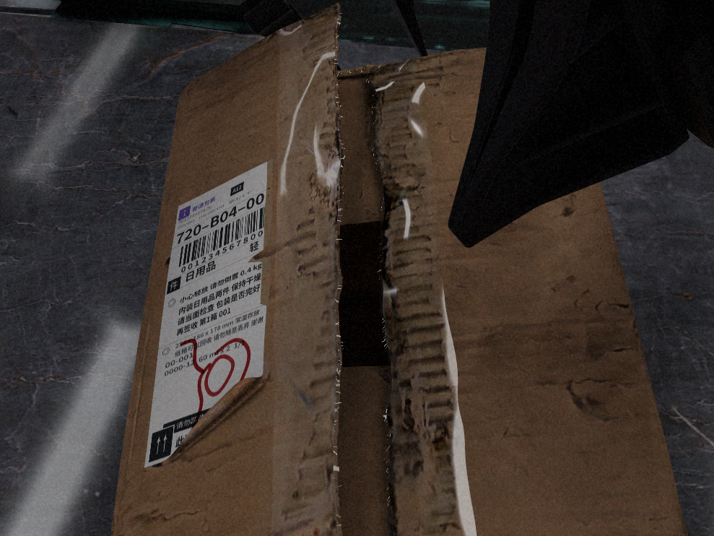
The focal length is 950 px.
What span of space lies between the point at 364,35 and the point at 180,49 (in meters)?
0.153

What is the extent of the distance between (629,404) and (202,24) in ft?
1.944

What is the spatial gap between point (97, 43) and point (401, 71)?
1.449 ft

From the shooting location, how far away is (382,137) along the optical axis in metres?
0.423

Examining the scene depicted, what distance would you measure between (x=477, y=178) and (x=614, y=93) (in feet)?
0.164

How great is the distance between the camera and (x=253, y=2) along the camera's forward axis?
501mm

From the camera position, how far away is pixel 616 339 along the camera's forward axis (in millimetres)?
341

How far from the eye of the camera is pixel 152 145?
0.714 m

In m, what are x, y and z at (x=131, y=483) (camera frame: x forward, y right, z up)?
(0.326, -0.078, -0.074)

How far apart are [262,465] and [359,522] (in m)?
0.042

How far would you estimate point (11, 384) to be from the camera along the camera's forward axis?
1.930 feet

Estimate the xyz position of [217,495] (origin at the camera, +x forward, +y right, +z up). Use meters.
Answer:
(0.302, -0.044, -0.072)

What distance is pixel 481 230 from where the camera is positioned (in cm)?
32.2

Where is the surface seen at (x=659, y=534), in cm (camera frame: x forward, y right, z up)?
(29.4, 9.4, -8.3)

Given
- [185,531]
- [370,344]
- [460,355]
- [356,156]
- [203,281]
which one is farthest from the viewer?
[370,344]

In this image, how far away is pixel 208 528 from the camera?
29.5 centimetres

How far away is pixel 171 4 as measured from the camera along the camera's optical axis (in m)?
0.806

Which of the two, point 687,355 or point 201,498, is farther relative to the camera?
point 687,355

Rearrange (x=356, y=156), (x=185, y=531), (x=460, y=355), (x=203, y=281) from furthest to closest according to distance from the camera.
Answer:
(x=356, y=156), (x=203, y=281), (x=460, y=355), (x=185, y=531)

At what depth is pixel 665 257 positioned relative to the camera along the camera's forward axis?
59.2cm

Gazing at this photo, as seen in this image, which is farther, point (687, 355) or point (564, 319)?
point (687, 355)

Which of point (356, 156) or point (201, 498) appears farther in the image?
point (356, 156)

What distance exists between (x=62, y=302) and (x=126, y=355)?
0.225 ft
